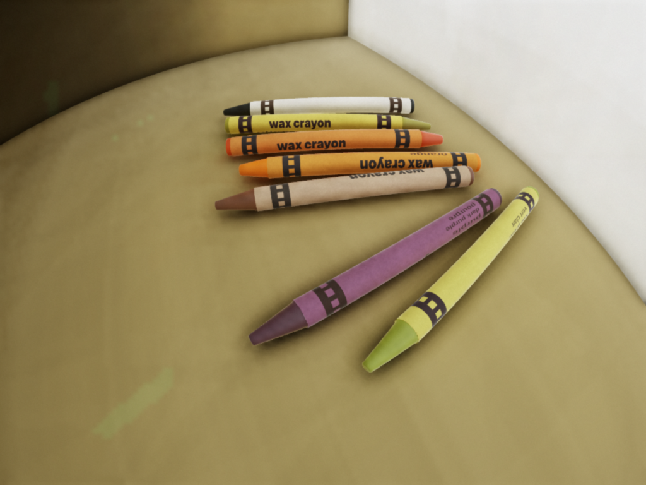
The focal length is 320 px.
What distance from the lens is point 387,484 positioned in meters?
0.055

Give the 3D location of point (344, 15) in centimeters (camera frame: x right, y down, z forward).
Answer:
(1.8, -18.9, 22.0)

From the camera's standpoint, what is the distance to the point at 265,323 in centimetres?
7.4

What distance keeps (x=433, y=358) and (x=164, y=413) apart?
68mm

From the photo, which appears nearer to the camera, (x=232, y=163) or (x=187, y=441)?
(x=187, y=441)

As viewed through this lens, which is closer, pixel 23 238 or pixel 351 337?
pixel 351 337

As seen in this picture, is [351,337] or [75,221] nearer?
[351,337]

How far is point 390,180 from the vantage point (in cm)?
10.3

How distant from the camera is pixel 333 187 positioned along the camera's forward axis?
0.101 metres

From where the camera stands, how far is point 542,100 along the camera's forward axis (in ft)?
0.336

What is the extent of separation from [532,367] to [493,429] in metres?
0.021

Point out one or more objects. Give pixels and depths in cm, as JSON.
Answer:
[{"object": "white wrapped crayon", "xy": [392, 101], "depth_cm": 13.9}, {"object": "red orange crayon", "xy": [359, 136], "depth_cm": 11.9}, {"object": "yellow green crayon", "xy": [412, 325], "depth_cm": 7.0}, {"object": "purple crayon", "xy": [469, 215], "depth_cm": 9.3}, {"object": "beige wrapped brown crayon", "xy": [299, 195], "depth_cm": 10.0}]

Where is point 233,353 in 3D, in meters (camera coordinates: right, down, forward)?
(-0.023, 0.028, 0.075)

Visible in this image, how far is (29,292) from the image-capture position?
0.083 metres

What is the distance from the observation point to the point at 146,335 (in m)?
0.077

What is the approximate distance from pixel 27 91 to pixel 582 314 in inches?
13.83

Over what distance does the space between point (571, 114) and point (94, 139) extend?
233 millimetres

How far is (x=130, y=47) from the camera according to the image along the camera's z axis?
175 mm
